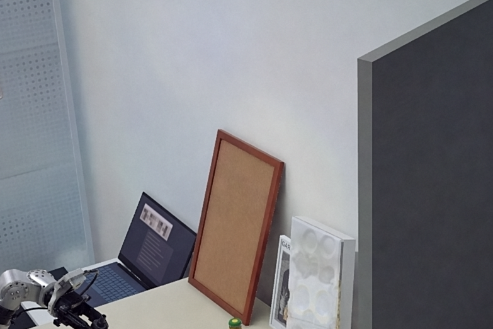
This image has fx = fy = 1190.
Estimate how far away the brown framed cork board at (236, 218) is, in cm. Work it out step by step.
Physical size ≈ 42.1 cm
Opposite edges: (219, 305), (251, 144)
Size in the image = √((251 - 219)² + (305 - 144)²) = 164 px
Depth = focal length · physical size / size in the image = 1190 · 42.1 / 164 = 305.5 cm
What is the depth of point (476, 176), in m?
1.72
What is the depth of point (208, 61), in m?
3.01
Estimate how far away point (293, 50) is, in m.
2.64
